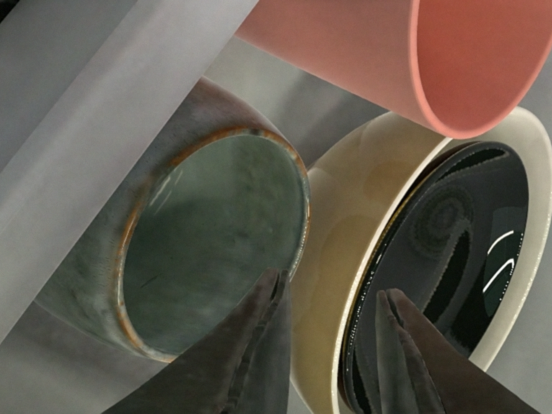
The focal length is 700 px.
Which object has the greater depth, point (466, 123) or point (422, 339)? Point (466, 123).
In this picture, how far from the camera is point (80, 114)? 12.8 centimetres.
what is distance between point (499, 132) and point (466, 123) 15.9 centimetres.
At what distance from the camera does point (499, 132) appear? 36.9 centimetres.
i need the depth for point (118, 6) 18.6 centimetres.
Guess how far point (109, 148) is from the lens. 13.3 centimetres.
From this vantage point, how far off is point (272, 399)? 12.5 centimetres.
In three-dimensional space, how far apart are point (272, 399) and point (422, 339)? 3.1 centimetres.
